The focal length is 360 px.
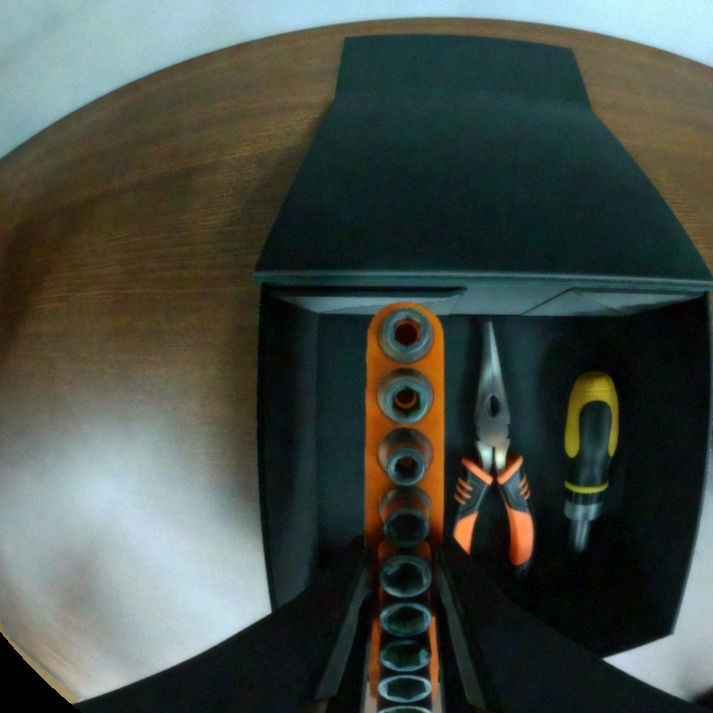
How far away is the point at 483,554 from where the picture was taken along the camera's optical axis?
0.614 ft

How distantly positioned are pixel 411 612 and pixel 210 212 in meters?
0.26

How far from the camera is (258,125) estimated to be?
0.23 m

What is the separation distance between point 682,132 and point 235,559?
48.8 centimetres

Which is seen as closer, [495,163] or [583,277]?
[583,277]

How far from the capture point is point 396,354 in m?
0.07

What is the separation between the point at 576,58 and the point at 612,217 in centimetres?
21.0

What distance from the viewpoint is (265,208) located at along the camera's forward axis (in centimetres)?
22.3

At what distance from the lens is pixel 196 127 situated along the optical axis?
0.24 metres

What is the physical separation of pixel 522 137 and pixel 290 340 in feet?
0.56

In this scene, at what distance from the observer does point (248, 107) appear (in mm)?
232

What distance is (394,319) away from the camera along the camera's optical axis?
65 mm

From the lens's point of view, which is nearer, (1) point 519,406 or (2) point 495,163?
(2) point 495,163

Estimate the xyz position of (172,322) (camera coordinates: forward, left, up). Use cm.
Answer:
(23.1, 13.0, 1.9)

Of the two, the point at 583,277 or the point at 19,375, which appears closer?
the point at 583,277

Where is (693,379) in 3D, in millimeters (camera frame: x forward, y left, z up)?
(114, -152, -18)

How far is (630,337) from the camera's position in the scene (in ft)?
0.57
